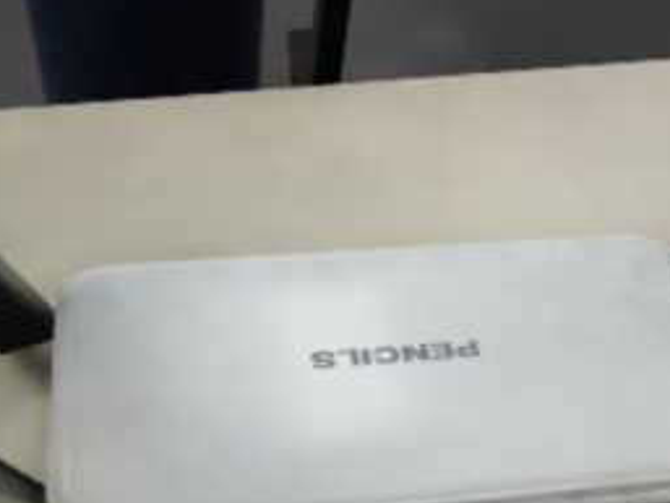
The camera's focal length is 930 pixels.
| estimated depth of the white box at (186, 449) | 25.3 cm |
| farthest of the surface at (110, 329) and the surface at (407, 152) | the surface at (407, 152) |
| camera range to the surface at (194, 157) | 35.7 cm |
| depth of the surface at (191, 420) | 25.8 cm |
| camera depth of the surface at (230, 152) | 36.0 cm |
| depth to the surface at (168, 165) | 35.3 cm |
